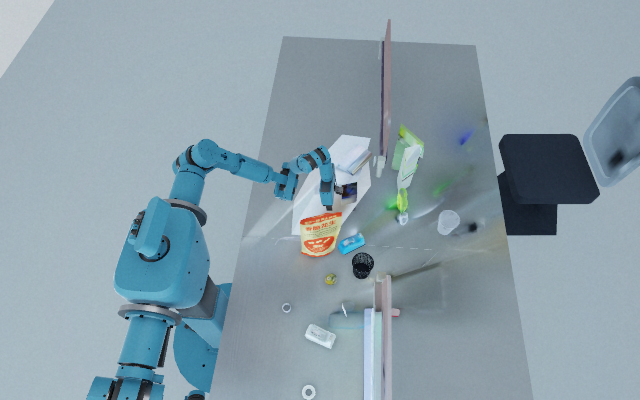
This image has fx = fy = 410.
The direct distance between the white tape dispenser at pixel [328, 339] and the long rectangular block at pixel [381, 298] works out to 0.26 meters.
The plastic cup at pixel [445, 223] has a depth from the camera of 1.78 meters.
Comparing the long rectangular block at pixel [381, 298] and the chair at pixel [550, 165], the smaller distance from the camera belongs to the long rectangular block.
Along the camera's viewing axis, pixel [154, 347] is 1.13 meters out.
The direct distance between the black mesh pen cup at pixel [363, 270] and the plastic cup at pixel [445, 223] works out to 0.41 meters.
